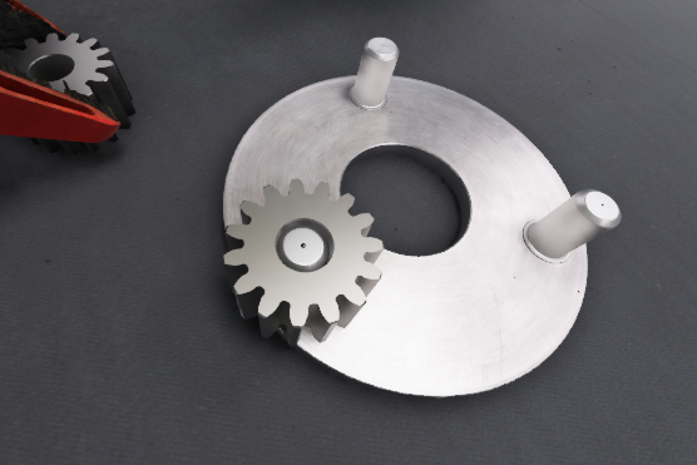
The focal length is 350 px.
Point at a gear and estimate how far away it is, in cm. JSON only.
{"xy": [352, 262], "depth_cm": 9.1}
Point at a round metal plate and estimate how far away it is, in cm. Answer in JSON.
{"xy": [494, 287], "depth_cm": 11.9}
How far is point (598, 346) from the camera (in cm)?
12.0
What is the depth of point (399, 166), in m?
0.153
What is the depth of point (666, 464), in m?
0.104
